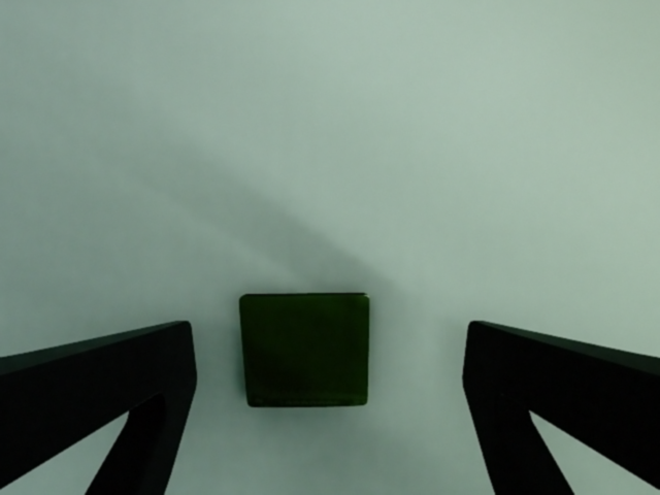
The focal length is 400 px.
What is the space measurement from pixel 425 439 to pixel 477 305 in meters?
0.042

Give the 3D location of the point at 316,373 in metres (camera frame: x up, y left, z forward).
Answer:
(-0.032, 0.003, 0.100)

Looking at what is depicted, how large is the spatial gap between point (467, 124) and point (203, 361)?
0.279ft

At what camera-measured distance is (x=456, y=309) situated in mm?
99

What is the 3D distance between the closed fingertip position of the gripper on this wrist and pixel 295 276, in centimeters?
2.3

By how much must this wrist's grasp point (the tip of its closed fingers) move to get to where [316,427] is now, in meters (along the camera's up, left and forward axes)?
(-0.028, 0.004, 0.030)

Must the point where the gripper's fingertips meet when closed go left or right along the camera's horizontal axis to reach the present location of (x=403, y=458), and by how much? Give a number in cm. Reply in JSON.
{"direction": "right", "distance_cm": 2.1}

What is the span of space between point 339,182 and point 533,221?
0.046 meters

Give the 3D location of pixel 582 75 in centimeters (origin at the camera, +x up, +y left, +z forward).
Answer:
(3.6, -5.3, 8.4)

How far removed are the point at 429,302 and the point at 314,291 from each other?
2.9 centimetres

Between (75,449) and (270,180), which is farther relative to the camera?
(75,449)

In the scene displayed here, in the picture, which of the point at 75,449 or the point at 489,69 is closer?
the point at 489,69

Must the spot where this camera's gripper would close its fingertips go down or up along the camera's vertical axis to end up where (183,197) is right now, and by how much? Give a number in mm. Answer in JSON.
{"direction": "up", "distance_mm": 32}

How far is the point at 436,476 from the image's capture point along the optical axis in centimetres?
11.4

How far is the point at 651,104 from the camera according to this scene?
0.281ft

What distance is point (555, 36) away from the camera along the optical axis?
82 millimetres

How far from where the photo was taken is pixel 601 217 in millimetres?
93

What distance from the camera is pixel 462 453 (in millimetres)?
112

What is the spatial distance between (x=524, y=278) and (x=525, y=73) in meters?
0.046

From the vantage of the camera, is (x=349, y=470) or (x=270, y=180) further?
(x=349, y=470)

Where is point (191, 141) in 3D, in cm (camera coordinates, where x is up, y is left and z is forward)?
(2.3, 3.0, 8.7)

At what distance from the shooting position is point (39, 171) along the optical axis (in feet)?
0.290

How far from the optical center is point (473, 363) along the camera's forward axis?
74mm

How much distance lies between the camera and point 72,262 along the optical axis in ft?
0.310

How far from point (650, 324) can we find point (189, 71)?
0.124 meters
